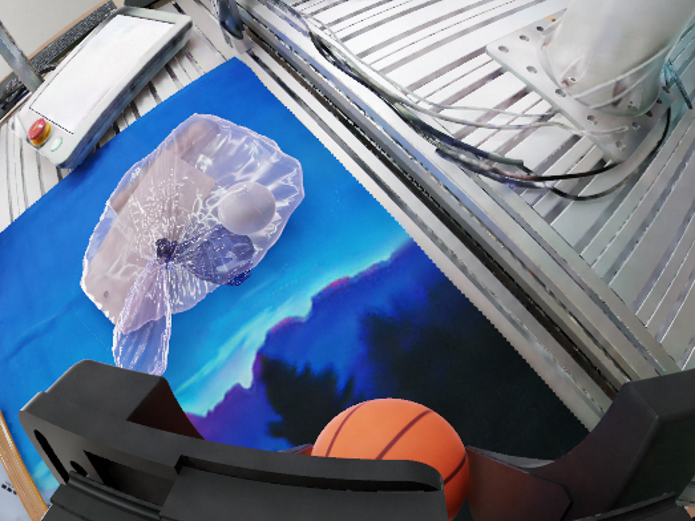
How far does the plastic bag at pixel x=190, y=213 sit from the gripper fingertips? -> 30.1 cm
